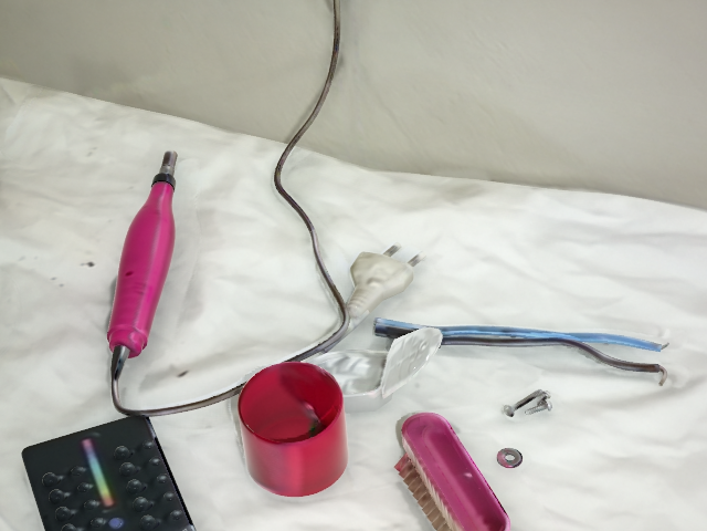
In the real scene, the red cup at column 298, row 412 and the pink scrub brush at column 453, row 505 are separated by 10.6 cm, point to point.
The z-distance from the camera to the pink scrub brush at column 453, row 505 is 80.6 cm.
Measured from the camera, the white power plug at column 376, row 278 is 92.9 cm away.
From where the picture was taken, the clear plastic shell at column 390, row 372 is about 86.1 cm away.
The distance from the camera to the red cup at column 298, row 412 is 86.3 cm.
Comparing how far the spot at column 540, row 527 and the spot at column 628, row 129 are from the camera, the farther is the spot at column 628, row 129.
From the clear plastic shell at column 390, row 372 to the white power plug at column 376, row 278 it is 8.5 cm.
